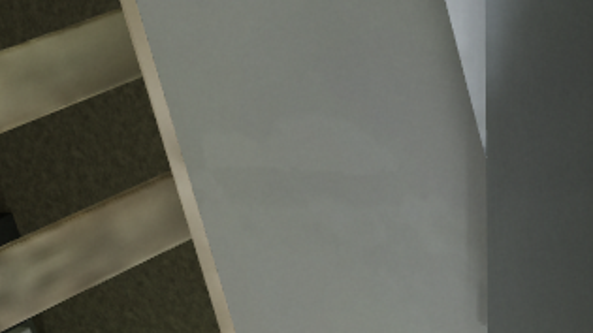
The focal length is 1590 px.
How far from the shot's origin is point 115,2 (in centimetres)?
165.3

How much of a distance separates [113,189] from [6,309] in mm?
1245

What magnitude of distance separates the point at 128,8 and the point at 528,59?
0.673 ft

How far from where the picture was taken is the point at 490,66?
13.95 inches

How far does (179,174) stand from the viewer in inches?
18.94

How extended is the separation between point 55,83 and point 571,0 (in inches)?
13.32

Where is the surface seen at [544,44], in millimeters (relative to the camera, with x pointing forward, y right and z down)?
(261, 41, -20)

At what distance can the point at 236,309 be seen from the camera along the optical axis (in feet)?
1.60

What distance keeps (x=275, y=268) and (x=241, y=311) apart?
0.083ft

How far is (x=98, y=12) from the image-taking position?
5.499 feet

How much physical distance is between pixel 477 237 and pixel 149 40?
11.9 cm

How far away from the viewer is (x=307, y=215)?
451 mm

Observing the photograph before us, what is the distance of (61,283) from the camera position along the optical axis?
54.5cm

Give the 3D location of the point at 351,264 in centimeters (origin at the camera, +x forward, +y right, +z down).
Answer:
(44.7, 1.5, 2.8)

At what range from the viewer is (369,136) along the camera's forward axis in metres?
0.42

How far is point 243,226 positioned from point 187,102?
40 millimetres

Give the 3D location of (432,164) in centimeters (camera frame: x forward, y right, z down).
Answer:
(41.3, 3.5, -0.1)

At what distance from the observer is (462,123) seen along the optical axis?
1.315 feet
